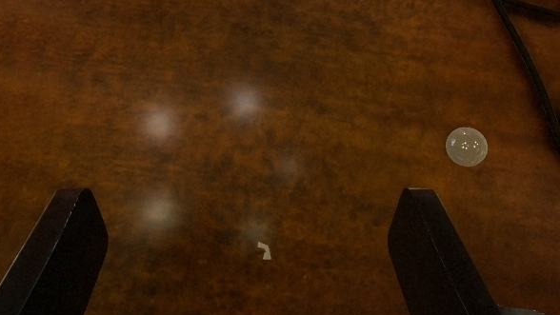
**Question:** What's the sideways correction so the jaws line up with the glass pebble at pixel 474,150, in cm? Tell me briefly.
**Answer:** Approximately 11.7 cm to the right.

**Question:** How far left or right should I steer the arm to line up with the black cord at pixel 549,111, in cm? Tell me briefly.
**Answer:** Looks like 16.5 cm to the right.

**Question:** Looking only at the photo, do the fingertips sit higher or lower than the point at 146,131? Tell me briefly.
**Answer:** In the photo, the fingertips appear lower than the point at 146,131.

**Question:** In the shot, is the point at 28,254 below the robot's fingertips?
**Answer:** Yes.

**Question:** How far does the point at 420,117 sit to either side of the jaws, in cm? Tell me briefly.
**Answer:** Approximately 9.5 cm to the right.

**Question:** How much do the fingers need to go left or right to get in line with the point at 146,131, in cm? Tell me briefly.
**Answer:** Estimate: 5.7 cm to the left.

